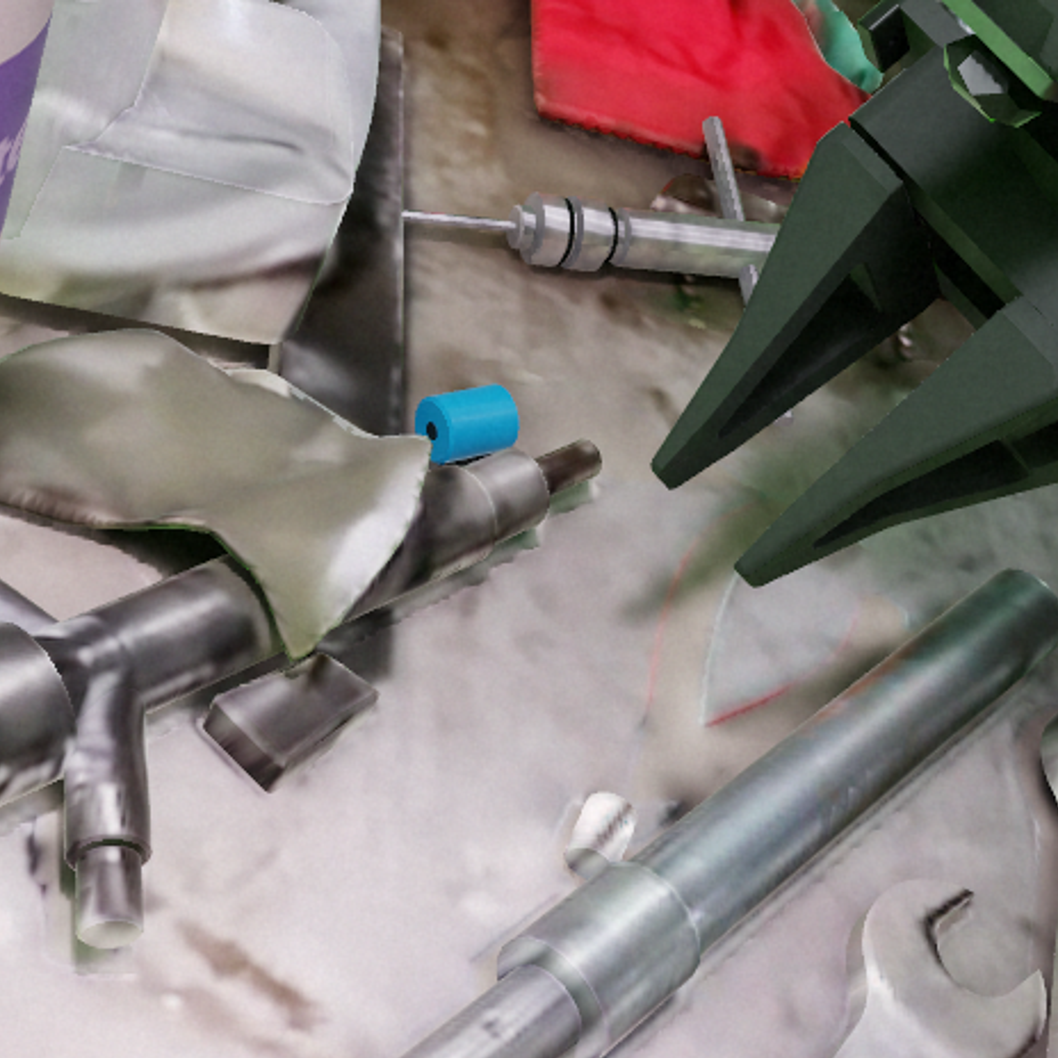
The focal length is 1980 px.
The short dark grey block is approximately 2.2 centimeters in width.
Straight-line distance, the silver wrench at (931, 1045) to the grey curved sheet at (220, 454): 20.2 centimeters.
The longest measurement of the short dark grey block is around 3.0 centimeters.
